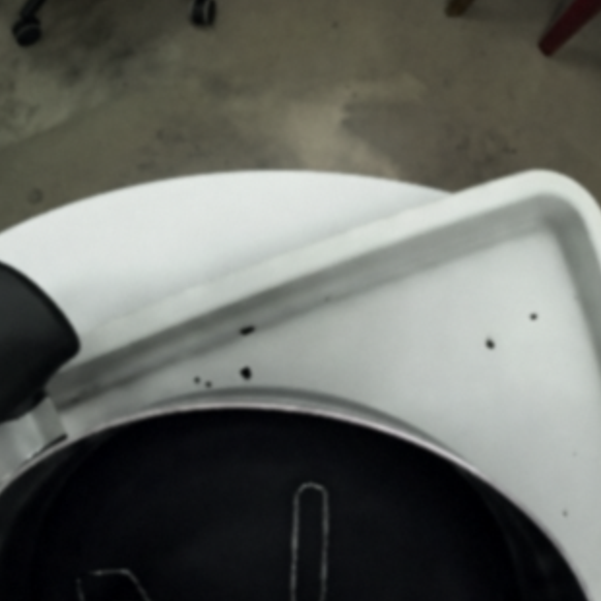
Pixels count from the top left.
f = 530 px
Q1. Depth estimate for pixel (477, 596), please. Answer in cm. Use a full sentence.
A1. Along the camera's viewing axis, pixel (477, 596) is 21.7 cm out.

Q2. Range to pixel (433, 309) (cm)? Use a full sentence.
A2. In camera coordinates, pixel (433, 309) has a depth of 24.1 cm.

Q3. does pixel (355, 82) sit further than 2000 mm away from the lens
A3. Nope.

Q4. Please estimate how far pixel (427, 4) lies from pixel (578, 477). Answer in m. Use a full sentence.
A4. The estimated distance from pixel (578, 477) to pixel (427, 4) is 1.091 m.

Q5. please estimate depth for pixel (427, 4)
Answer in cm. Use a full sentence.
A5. Along the camera's viewing axis, pixel (427, 4) is 102.2 cm out.

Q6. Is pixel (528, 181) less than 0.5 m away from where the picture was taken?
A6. Yep.

